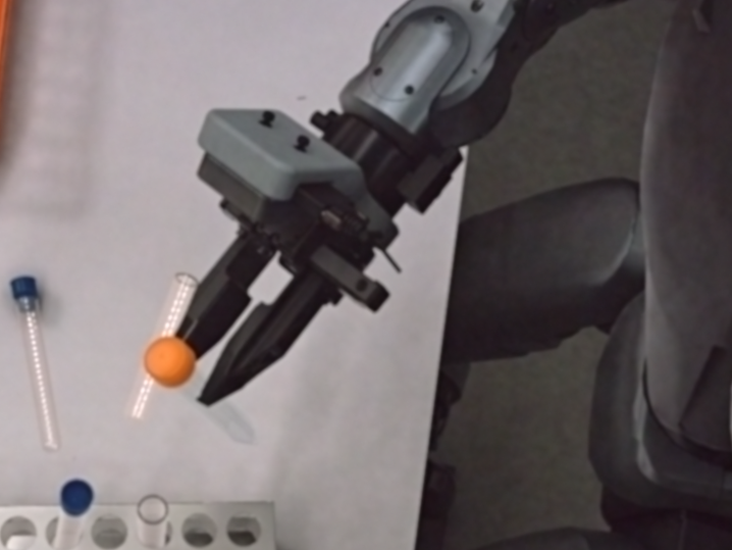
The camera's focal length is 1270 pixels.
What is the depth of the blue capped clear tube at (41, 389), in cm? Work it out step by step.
Physical size ≈ 9.8 cm
Edge pixels: (26, 297), (52, 453)
Size in the image = √((52 − 26)² + (453 − 297)²) = 158 px
Distance = focal length × physical size / size in the image = 1270 × 9.8 / 158 = 78.8 cm
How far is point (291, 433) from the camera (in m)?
0.76
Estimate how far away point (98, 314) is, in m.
0.78
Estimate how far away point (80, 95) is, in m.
0.82
